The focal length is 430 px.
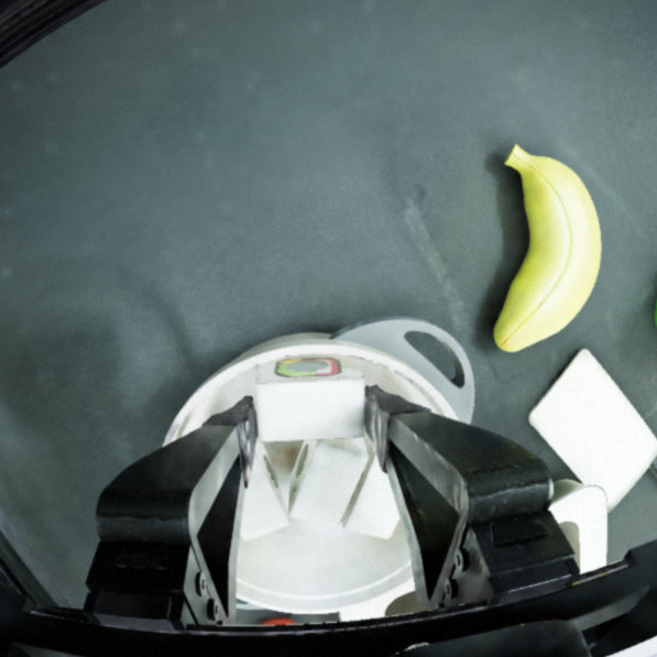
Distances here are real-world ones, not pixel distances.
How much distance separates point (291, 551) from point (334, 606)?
0.039 m

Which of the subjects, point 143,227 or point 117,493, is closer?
point 117,493

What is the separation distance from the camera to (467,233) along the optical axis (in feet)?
0.624

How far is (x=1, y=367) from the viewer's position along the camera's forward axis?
0.596 feet

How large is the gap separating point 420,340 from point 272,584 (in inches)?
5.08

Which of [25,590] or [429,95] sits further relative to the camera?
[25,590]

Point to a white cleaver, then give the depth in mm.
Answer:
(614, 430), 211 mm

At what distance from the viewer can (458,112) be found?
7.09 inches

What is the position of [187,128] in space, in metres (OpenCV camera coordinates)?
(-0.062, -0.091, 0.172)

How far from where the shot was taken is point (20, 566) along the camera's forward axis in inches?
8.03

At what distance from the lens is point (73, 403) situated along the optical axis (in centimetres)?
18.8

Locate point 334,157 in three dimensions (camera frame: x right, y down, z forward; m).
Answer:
(0.003, -0.075, 0.180)

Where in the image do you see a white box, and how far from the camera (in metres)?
(316,477), 0.160 metres

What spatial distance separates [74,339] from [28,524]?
128 mm

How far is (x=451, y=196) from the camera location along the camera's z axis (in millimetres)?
187

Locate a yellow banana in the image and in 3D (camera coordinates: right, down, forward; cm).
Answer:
(575, 265), at (10.5, -2.8, 16.2)

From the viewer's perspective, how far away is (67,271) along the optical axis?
0.178 metres

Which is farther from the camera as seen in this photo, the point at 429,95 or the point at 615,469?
the point at 615,469

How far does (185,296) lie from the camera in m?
0.185

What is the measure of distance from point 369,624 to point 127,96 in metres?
0.216
